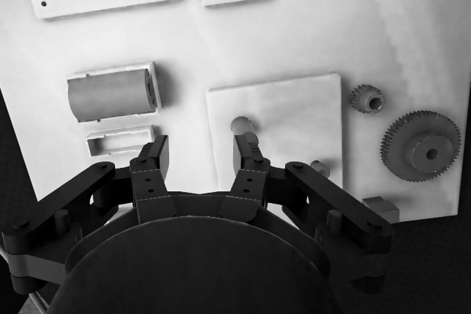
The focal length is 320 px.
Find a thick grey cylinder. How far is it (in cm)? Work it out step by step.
Location: (103, 91)
Edges: (107, 73), (113, 116)
Apparent size = sqrt((113 - 107)^2 + (116 - 73)^2) = 43 px
Physical size ≈ 3.3 cm
Distance from the camera = focal length * physical size / apparent size = 320 * 3.3 / 43 = 24.6 cm
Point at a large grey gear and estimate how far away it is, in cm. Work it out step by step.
Location: (407, 149)
Edges: (406, 181), (434, 112)
Apparent size = sqrt((434 - 406)^2 + (181 - 112)^2) = 74 px
Physical size ≈ 6.3 cm
Distance from the camera = focal length * physical size / apparent size = 320 * 6.3 / 74 = 27.2 cm
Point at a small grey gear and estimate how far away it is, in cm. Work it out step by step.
Location: (363, 96)
Edges: (351, 91), (383, 107)
Apparent size = sqrt((383 - 351)^2 + (107 - 91)^2) = 36 px
Physical size ≈ 2.7 cm
Distance from the camera = focal length * physical size / apparent size = 320 * 2.7 / 36 = 24.0 cm
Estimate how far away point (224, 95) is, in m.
0.25
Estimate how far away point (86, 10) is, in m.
0.24
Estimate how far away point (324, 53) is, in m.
0.26
